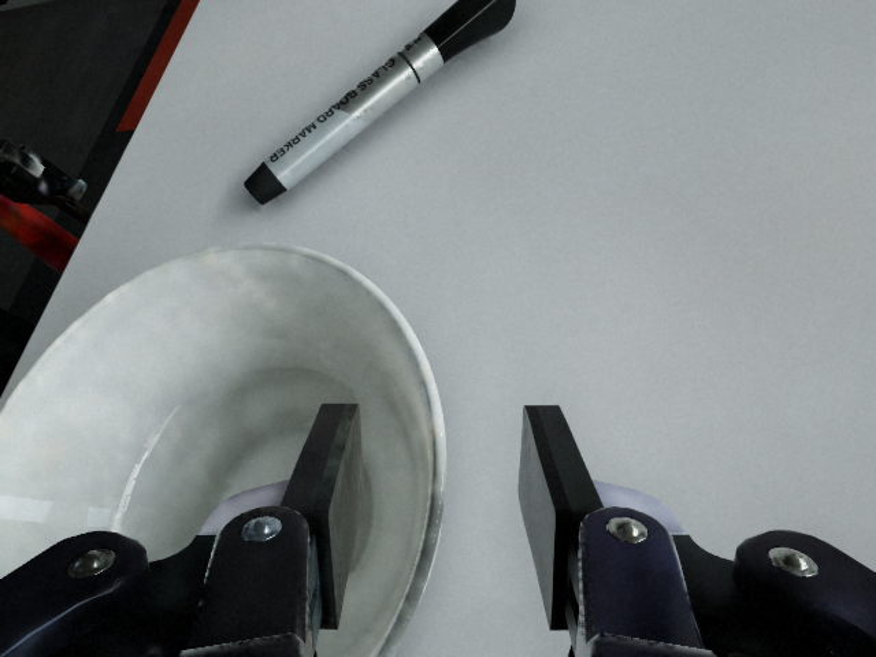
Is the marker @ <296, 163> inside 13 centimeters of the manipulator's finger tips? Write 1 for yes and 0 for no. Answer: 0
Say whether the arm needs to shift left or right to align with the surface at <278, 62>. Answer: I'm going with left.
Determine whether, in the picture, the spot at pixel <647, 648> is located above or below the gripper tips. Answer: In the picture, the spot at pixel <647, 648> is below the gripper tips.
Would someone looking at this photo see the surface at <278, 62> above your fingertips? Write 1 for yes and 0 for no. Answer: 1.
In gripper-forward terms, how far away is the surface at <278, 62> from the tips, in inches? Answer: I'd say 8.4 inches.
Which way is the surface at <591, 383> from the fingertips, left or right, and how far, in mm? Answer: Something like 46 millimeters right.
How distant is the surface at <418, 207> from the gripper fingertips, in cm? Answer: About 12.8 centimeters straight-line.
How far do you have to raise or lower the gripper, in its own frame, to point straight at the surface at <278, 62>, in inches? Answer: It's 3.8 inches up in the gripper's frame.
